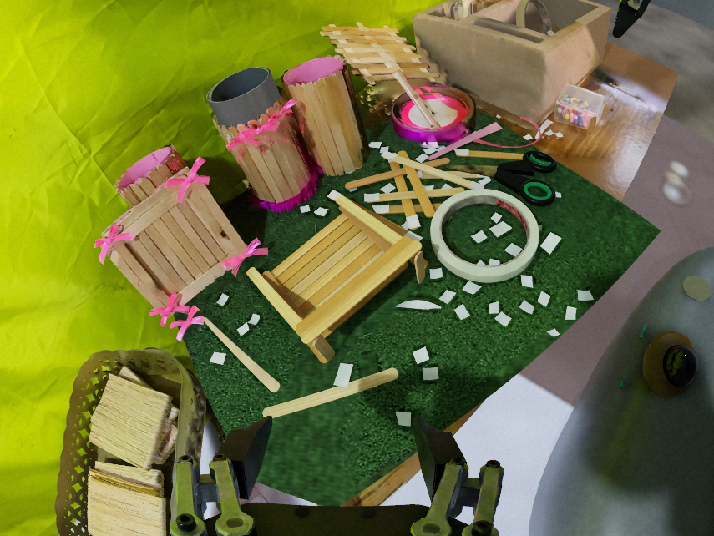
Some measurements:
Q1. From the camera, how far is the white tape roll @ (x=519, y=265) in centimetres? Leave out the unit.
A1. 28.2

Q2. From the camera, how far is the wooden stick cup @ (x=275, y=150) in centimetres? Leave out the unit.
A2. 32.8

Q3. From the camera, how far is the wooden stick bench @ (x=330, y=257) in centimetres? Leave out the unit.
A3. 33.4

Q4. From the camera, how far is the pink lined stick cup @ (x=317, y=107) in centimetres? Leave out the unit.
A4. 32.3

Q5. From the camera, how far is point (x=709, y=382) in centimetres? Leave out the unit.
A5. 23.2

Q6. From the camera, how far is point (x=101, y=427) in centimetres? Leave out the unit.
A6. 34.0

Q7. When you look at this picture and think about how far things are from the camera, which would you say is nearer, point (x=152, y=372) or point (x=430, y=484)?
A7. point (x=430, y=484)

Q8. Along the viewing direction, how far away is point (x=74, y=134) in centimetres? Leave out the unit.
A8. 25.8

